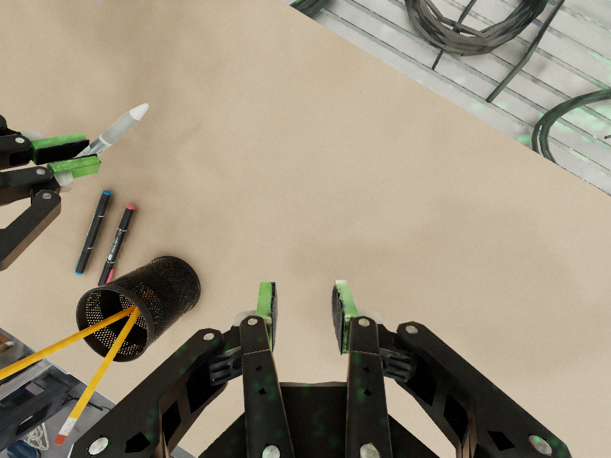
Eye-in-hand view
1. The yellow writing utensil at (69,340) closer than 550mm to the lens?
yep
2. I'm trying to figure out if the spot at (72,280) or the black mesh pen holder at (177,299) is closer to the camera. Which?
the black mesh pen holder at (177,299)
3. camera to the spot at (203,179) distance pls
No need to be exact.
around 31cm
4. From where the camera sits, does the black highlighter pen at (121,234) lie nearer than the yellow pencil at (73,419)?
nope
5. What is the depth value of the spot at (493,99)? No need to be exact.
around 38cm
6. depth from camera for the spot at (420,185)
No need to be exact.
around 28cm
